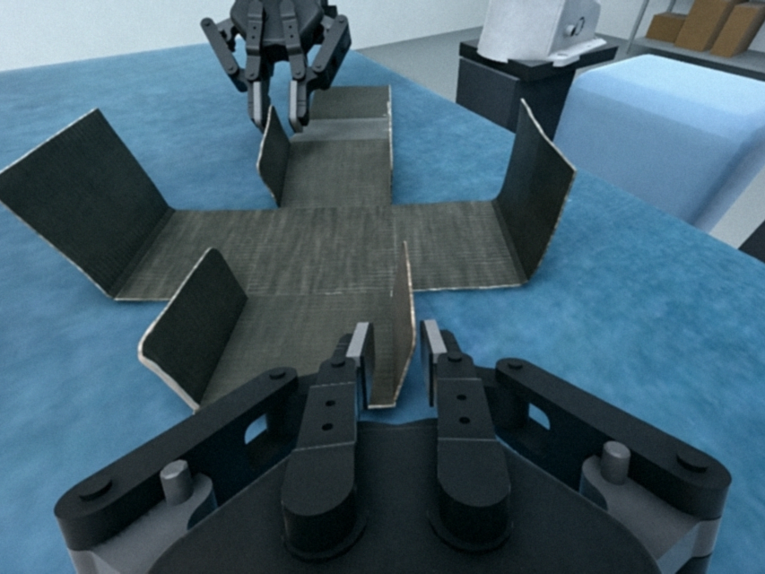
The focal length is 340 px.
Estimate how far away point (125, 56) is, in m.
0.634
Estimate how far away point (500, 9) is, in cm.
51.1
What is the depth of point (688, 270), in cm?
24.4
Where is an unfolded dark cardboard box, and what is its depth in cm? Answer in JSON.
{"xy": [230, 317], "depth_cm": 20.6}
